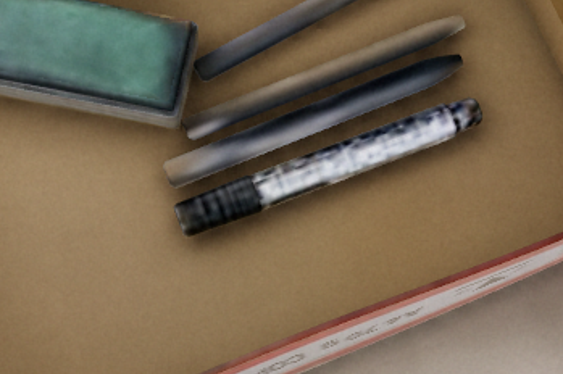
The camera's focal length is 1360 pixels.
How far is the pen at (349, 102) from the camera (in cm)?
62.4
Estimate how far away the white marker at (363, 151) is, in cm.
62.0
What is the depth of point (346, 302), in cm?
60.8
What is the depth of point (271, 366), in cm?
56.1
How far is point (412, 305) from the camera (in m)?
0.56
